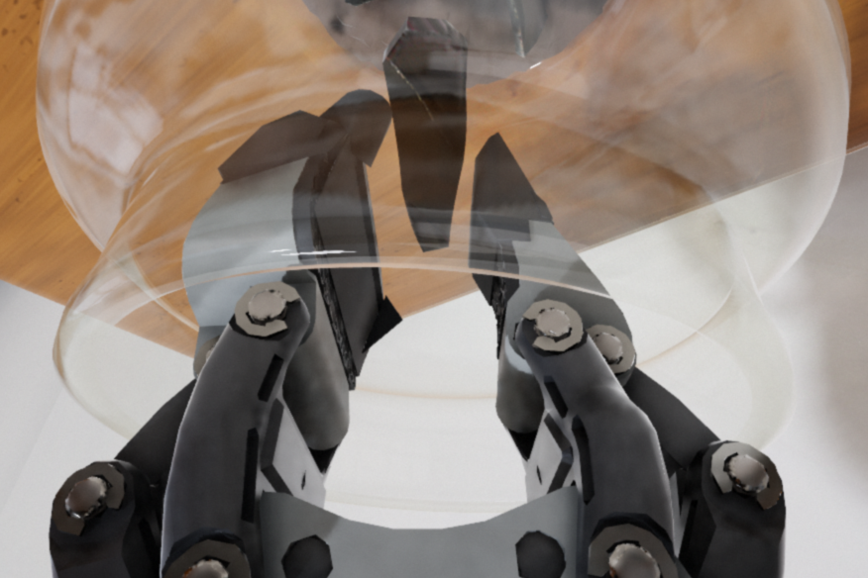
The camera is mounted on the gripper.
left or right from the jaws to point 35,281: left
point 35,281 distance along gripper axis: 13.7 cm
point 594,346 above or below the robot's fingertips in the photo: below
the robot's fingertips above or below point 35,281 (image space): above
